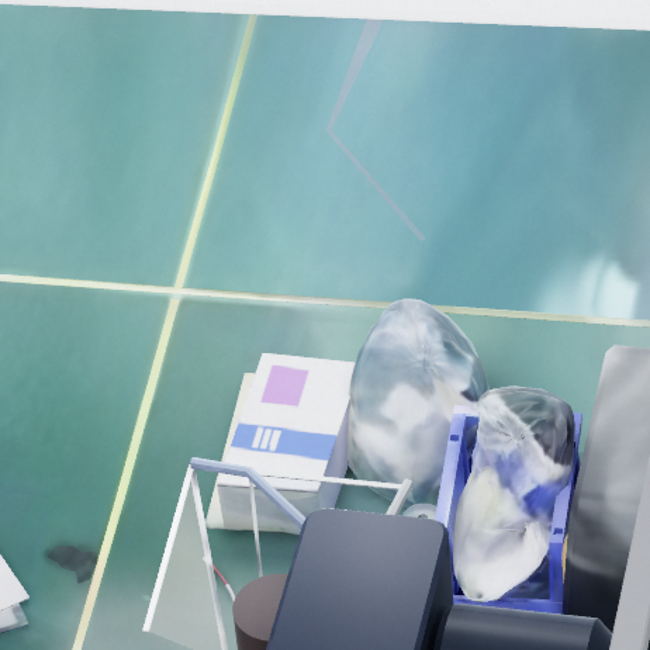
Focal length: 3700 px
Q1. How far back from the lens is the transparent guard panel at column 185, row 595? Answer in feet.
A1. 12.5 ft

Q2. What's the depth to the small plastic bag at column 521, row 462? Answer in feet.
A2. 14.3 ft

Q3. Work out how far the spot at pixel column 573, row 629 is from the camera's viewpoint. Answer in feet.
A3. 11.8 ft

Q4. what's the real distance the transparent guard panel at column 185, row 595 to the small plastic bag at column 521, row 462
Answer in feet.
A4. 2.2 ft

Q5. The spot at pixel column 487, row 635 or the spot at pixel column 334, row 362: which one is farther away from the camera?
A5. The spot at pixel column 334, row 362

Q6. distance camera the spot at pixel column 550, row 529
Answer in feet.
A6. 14.3 ft

